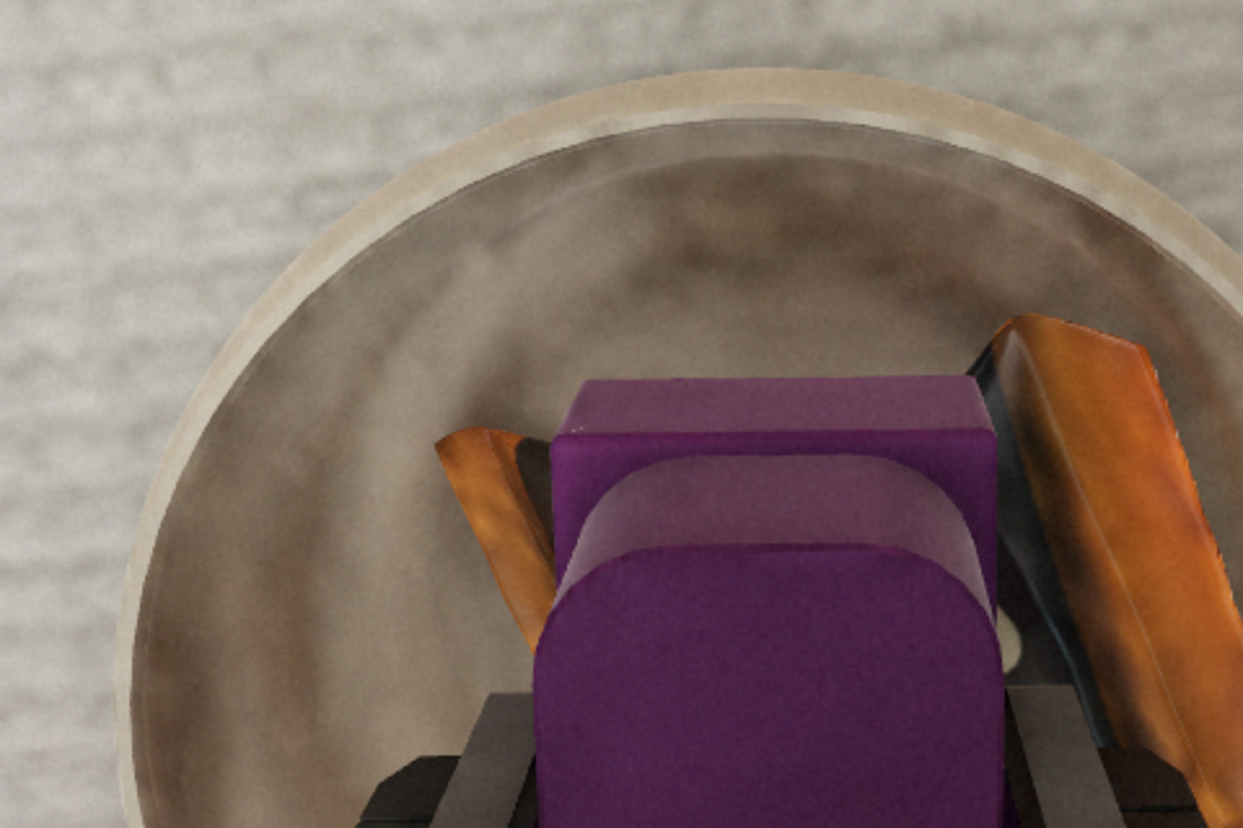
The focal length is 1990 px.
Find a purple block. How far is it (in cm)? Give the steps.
Pixel: (845, 715)
Opposite edges: (533, 721), (1004, 721)
Apparent span = 1004 - 533 = 471 px
True span ~ 2.8 cm
Distance = focal length * true span / apparent span = 1990 * 2.8 / 471 = 11.8 cm
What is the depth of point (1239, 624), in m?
0.17
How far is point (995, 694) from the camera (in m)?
0.12
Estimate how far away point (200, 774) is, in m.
0.18
